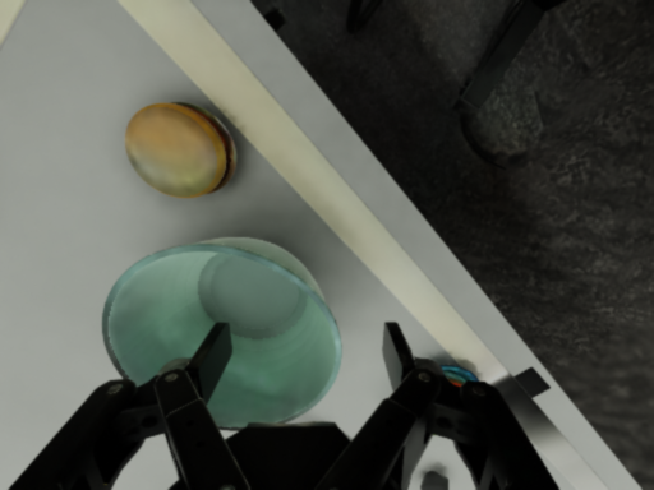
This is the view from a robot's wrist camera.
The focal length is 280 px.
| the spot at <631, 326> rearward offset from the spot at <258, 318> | 100.6 centimetres |
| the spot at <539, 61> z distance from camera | 87.0 centimetres |
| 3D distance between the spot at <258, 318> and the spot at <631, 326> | 180.3 centimetres |
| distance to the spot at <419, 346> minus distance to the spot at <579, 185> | -72.6 centimetres |
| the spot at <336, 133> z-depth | 21.4 centimetres |
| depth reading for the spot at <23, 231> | 24.2 centimetres |
